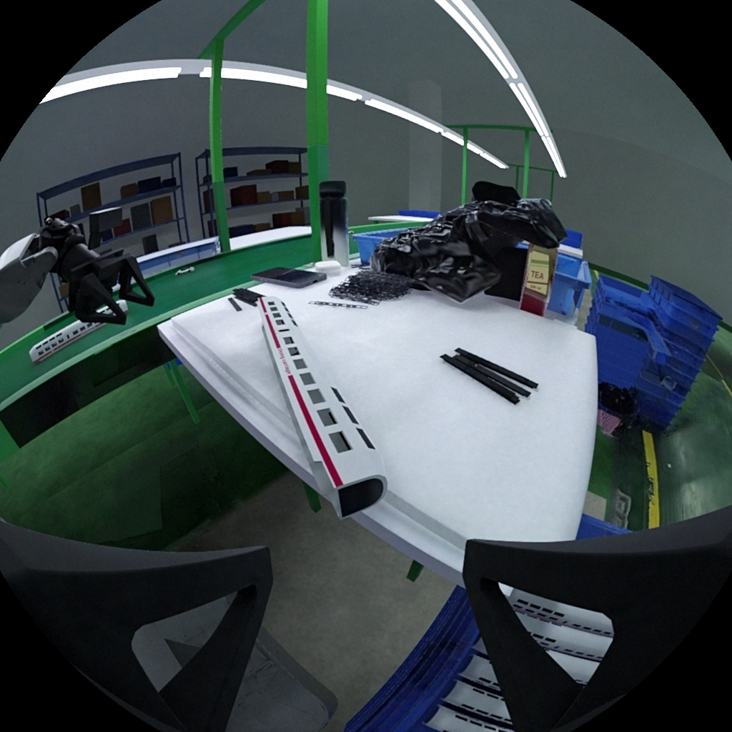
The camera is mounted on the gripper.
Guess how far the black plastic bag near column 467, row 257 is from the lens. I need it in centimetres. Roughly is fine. 40cm
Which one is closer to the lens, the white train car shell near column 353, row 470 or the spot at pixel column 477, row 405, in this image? The white train car shell near column 353, row 470
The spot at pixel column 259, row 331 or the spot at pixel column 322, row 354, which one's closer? The spot at pixel column 322, row 354
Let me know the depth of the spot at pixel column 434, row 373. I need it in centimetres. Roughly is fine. 27cm
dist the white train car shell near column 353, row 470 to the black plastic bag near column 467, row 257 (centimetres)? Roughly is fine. 38cm
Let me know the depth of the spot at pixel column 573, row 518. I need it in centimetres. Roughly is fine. 13cm
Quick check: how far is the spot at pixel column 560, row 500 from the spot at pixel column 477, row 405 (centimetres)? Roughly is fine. 10cm
